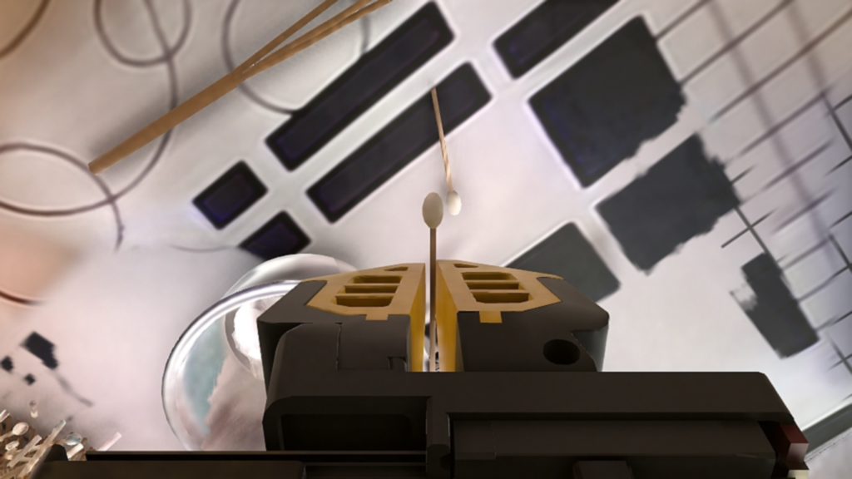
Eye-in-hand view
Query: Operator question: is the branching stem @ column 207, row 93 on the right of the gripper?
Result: No
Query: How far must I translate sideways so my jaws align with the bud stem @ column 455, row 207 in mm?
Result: I'd say 8 mm to the right.
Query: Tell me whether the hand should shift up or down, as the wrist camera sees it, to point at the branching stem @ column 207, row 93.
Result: Up, as the camera sees it.
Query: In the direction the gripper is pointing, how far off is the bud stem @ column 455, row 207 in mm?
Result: Something like 63 mm.
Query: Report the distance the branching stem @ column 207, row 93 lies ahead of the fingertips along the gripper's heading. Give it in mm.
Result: 52 mm forward.
